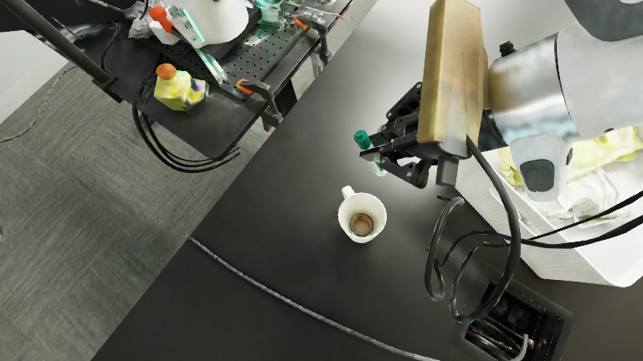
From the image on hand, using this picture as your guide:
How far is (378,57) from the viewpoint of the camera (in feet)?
2.45

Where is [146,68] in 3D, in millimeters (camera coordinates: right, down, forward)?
(-466, -297, 761)

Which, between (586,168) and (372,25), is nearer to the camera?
(586,168)

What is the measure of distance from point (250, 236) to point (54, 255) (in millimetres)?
1462

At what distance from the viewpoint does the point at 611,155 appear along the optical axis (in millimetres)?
534

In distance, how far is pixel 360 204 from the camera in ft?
1.79

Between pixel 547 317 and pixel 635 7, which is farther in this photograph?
pixel 547 317

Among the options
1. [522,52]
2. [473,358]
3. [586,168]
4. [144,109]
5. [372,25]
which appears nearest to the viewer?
[522,52]

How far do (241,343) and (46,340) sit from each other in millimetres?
1377

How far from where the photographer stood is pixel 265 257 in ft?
1.94

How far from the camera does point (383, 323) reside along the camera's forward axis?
527mm

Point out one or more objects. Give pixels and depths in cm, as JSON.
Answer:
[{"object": "white mug", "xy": [371, 202], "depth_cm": 52.4}]

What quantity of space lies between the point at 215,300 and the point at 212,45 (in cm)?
57.2

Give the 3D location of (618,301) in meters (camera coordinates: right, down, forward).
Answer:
(0.519, 0.211, 0.501)

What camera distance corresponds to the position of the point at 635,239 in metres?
0.45

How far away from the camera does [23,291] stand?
1.38 meters

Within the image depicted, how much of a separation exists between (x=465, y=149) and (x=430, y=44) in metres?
0.10

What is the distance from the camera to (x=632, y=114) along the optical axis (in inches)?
7.40
